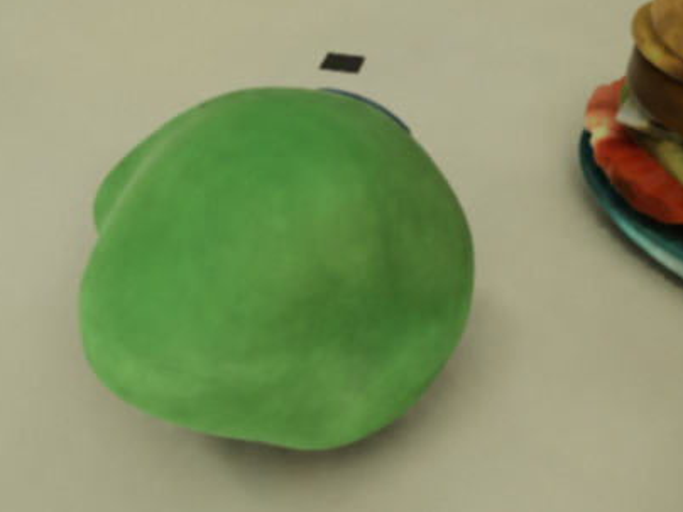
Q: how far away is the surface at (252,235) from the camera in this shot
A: 9.3 centimetres
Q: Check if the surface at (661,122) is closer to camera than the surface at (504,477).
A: nope
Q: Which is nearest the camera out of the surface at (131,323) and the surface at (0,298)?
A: the surface at (131,323)
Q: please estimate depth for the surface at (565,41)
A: 27.8 centimetres
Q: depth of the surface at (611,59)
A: 26.5 centimetres
